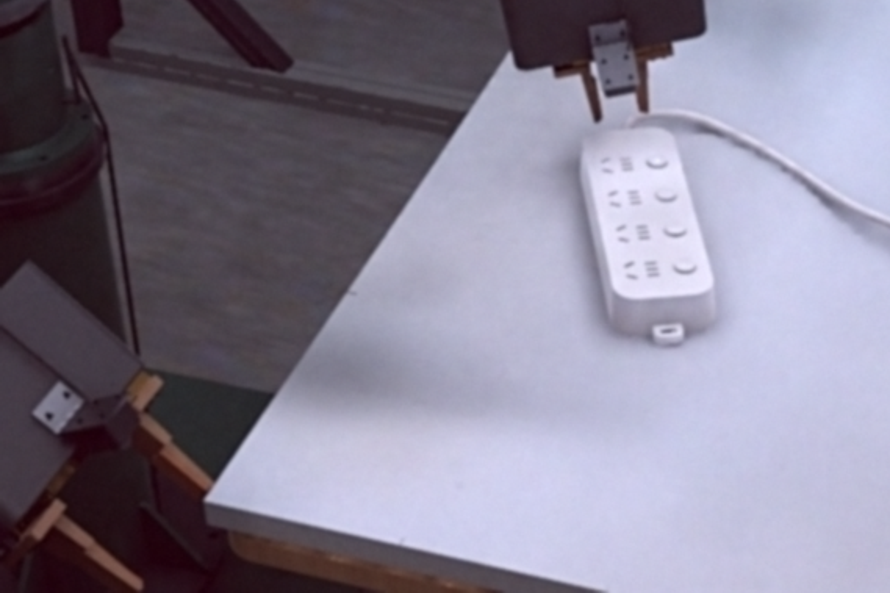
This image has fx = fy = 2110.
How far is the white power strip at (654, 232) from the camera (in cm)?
144.7
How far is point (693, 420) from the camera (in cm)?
131.8
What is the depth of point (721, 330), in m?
1.393
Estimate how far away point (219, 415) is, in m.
2.027
